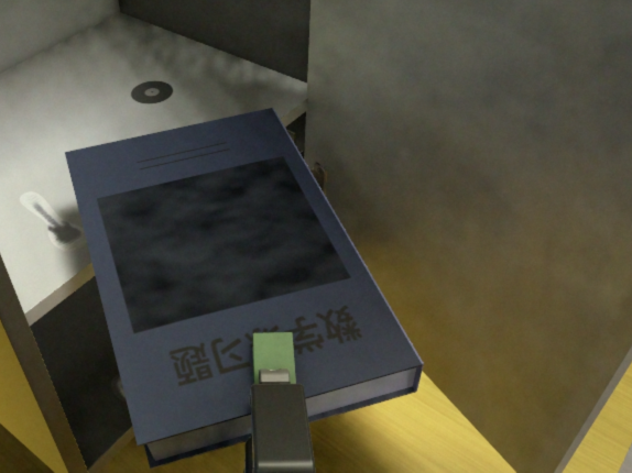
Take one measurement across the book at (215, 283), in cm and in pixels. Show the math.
Real size: about 16.6 cm
Edge pixels: (104, 311), (356, 248)
Size in the image = sqrt((356 - 104)^2 + (311 - 248)^2) = 260 px
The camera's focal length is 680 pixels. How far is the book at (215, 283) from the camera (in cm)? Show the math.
Depth = focal length * real size / size in the image = 680 * 16.6 / 260 = 43.4 cm
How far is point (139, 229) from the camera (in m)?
0.458
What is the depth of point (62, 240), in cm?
52.4
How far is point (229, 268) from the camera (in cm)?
43.6
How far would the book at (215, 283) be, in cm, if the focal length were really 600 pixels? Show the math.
Depth = focal length * real size / size in the image = 600 * 16.6 / 260 = 38.3 cm
